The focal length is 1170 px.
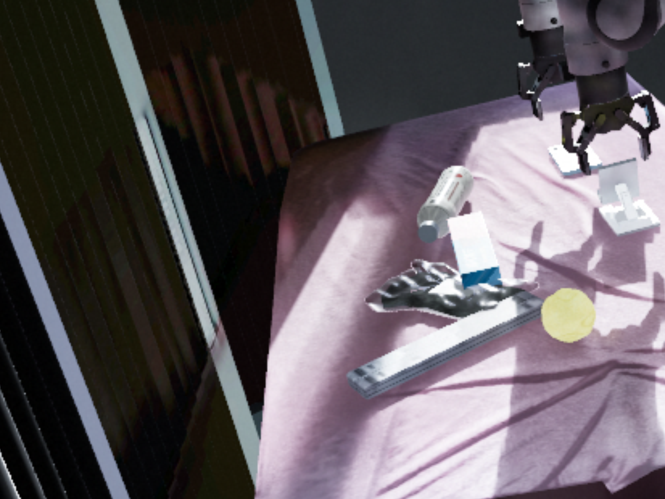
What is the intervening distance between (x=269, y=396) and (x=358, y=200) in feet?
2.259

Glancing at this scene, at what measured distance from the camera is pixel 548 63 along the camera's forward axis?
6.577ft

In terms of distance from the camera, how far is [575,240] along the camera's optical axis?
5.824 feet

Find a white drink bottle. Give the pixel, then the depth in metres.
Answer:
(443, 210), 1.886 metres

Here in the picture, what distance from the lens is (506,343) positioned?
1.533 metres

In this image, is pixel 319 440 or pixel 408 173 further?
pixel 408 173

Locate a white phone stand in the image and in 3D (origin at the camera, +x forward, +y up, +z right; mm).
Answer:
[638,214], at (1781, 54, 471)

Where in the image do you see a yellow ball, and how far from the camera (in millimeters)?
[565,319], 1455 millimeters

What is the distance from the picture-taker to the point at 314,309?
177.9 cm

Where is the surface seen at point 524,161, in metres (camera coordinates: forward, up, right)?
(2.147, 0.162, 0.354)

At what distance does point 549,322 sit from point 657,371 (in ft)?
0.506

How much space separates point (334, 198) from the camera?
7.265ft

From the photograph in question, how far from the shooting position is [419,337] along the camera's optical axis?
1.612m

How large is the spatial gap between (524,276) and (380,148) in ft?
2.561

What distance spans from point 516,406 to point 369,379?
0.678 ft

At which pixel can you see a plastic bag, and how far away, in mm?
(419, 293), 1679 mm

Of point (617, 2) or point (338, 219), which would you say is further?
point (338, 219)

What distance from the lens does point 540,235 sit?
1824mm

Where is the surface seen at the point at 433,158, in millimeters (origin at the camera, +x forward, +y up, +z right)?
(2287, 178, 199)

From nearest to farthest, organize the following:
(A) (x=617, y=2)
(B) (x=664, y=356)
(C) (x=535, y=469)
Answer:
(C) (x=535, y=469) → (B) (x=664, y=356) → (A) (x=617, y=2)

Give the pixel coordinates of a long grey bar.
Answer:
[532, 306]

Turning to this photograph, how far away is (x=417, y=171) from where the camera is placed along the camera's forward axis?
2.241 m
